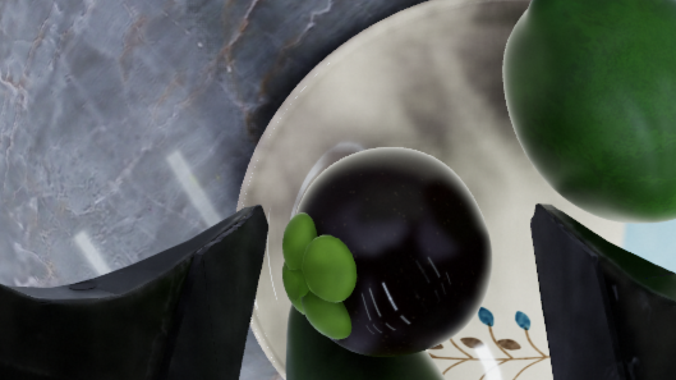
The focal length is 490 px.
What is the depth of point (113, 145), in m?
0.18
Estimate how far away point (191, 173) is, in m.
0.18
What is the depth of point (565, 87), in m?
0.11
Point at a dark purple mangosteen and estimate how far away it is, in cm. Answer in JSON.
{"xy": [389, 252], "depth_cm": 11.7}
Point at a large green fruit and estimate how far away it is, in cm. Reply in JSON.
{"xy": [603, 63], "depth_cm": 10.1}
